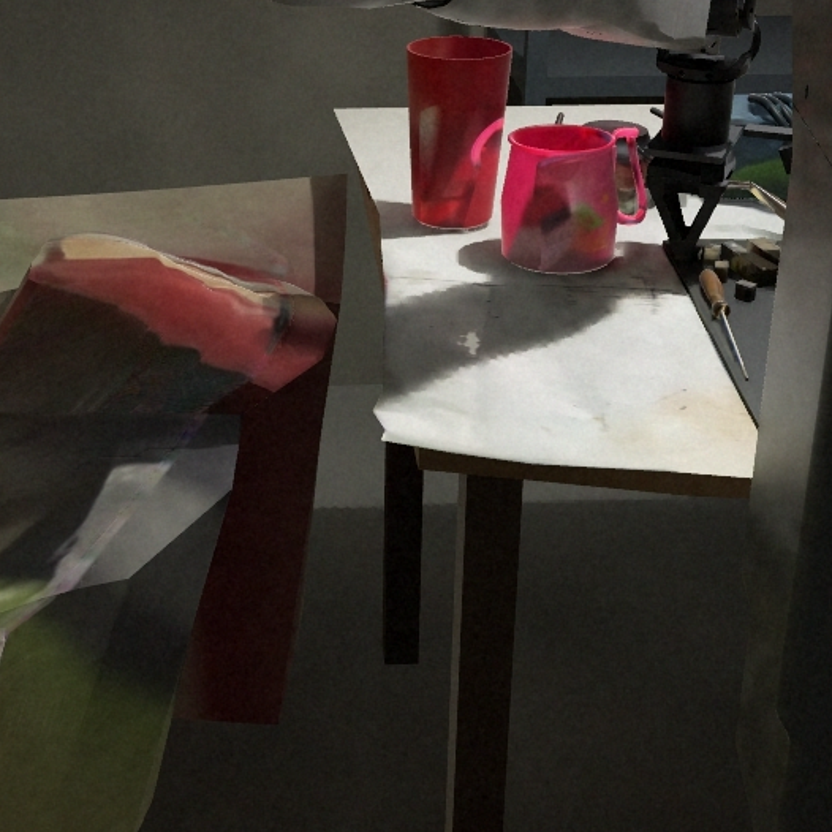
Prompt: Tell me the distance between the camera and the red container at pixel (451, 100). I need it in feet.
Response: 5 ft

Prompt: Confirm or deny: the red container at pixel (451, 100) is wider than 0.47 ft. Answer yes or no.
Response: No

